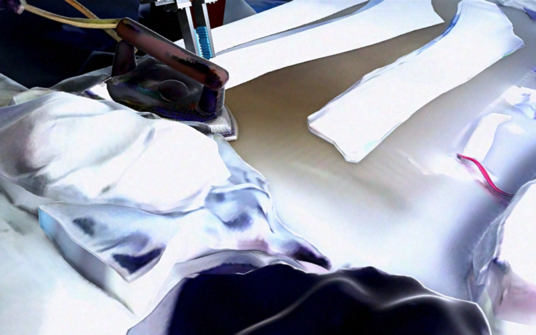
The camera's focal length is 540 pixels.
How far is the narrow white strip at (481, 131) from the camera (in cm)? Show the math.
Actual size ≈ 3.2 cm
Opposite edges: (475, 128), (493, 139)
Size in the image = √((493 − 475)² + (139 − 128)²) = 21 px
Distance = focal length × actual size / size in the image = 540 × 3.2 / 21 = 82.3 cm
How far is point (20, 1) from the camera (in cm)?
67.9
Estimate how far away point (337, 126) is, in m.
0.78
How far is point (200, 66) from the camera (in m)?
0.67
